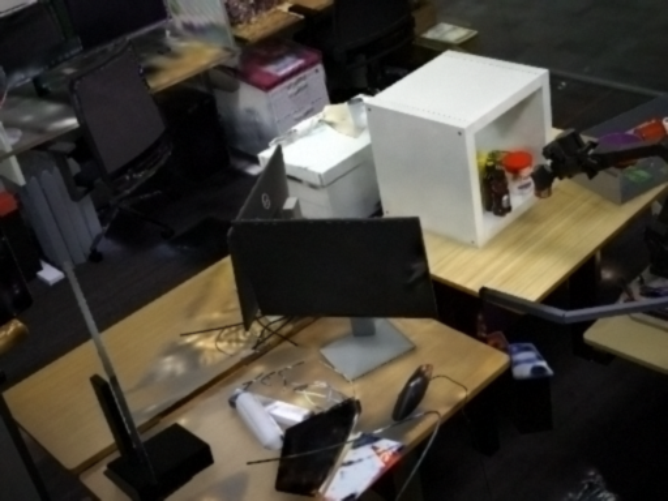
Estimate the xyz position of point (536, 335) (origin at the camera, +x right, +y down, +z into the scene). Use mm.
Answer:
(805, 339, 3965)

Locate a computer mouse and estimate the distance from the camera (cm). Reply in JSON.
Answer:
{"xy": [411, 395], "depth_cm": 268.4}

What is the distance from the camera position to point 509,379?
11.355ft

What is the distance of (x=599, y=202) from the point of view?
10.225 feet

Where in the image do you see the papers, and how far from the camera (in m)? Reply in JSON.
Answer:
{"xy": [350, 487], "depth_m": 2.476}

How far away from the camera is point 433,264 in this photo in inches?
118.19

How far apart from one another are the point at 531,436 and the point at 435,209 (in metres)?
0.98

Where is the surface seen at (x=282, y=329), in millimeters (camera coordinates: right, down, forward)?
(-157, 240, 3040)

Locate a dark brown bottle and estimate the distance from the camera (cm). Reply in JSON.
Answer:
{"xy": [489, 192], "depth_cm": 306.9}

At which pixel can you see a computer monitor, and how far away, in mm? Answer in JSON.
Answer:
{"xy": [343, 285], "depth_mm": 2753}

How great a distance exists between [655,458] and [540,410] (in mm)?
406

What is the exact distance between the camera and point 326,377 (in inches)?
112.76

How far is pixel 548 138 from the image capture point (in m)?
3.12

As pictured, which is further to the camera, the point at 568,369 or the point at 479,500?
the point at 568,369

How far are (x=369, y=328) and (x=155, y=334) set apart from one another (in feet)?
2.27

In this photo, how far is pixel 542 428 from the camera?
352.5cm

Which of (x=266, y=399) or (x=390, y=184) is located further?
(x=390, y=184)

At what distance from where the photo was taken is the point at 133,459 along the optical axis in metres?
2.57

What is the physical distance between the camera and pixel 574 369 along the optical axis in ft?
12.35

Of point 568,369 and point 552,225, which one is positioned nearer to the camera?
point 552,225

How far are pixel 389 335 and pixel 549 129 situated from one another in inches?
32.53
